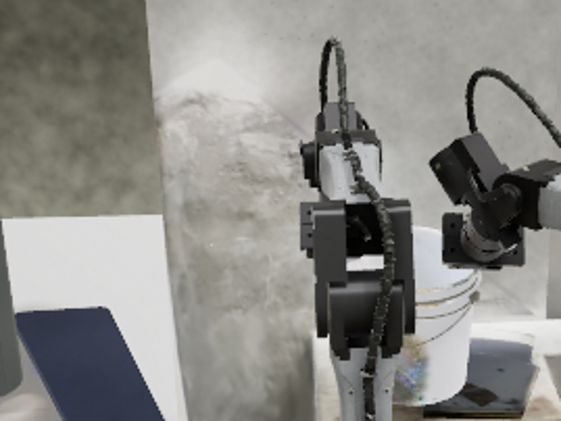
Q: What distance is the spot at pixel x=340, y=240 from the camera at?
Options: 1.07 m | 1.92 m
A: 1.07 m
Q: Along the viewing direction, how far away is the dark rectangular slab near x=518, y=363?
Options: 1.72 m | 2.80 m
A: 1.72 m
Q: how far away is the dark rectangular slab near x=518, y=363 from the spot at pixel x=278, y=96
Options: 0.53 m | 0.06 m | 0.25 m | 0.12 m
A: 0.53 m
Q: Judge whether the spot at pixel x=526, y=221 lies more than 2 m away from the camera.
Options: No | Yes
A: No
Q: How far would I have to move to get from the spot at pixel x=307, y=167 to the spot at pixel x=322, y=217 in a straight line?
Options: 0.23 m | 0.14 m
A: 0.23 m
